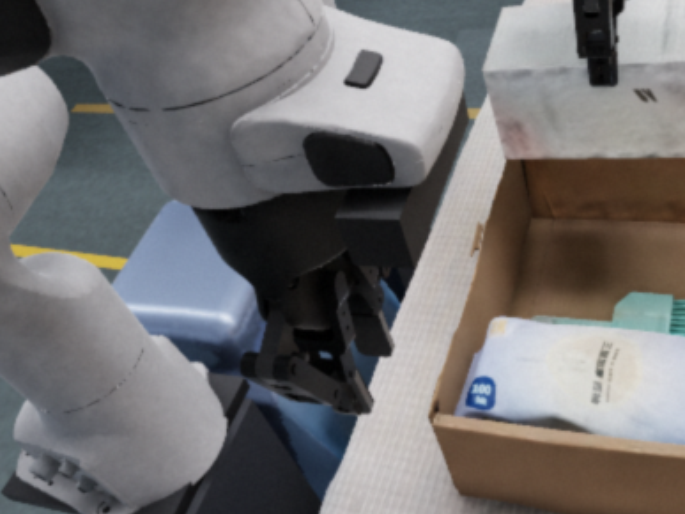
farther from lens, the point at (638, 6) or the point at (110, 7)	point at (638, 6)
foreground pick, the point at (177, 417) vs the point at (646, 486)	point at (646, 486)
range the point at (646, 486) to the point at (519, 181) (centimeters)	37.2
